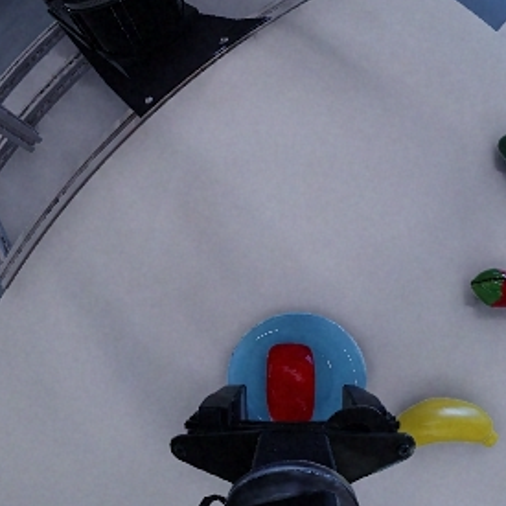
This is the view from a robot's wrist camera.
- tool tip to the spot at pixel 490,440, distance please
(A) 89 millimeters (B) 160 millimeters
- B
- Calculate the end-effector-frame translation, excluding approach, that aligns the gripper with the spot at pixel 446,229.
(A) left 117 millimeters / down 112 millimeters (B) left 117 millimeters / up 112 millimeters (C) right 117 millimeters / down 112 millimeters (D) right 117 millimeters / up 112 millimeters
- D
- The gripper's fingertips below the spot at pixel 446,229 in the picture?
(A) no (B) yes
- B
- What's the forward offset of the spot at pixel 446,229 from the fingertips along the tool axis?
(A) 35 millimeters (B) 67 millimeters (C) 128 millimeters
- A
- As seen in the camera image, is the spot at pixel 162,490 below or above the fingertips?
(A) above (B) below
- B
